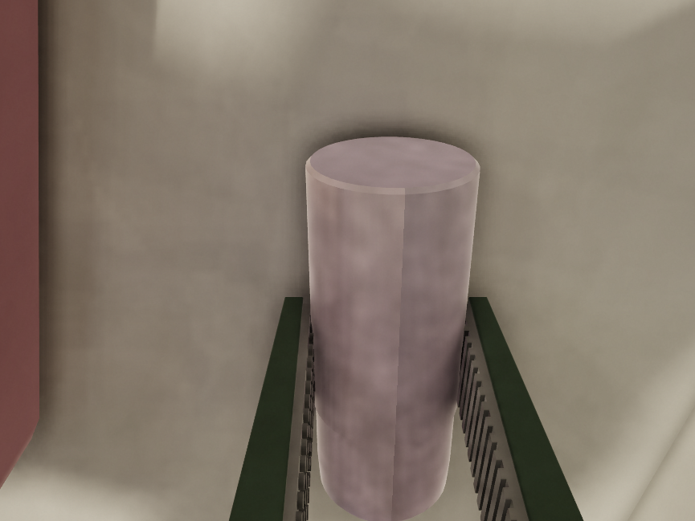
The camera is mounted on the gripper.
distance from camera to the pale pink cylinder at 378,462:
15.3 centimeters.
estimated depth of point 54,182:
16.3 centimeters.
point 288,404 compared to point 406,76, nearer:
Point 288,404.
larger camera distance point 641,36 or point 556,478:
Point 641,36.
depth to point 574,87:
15.4 centimeters.
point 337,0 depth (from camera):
14.4 centimeters.
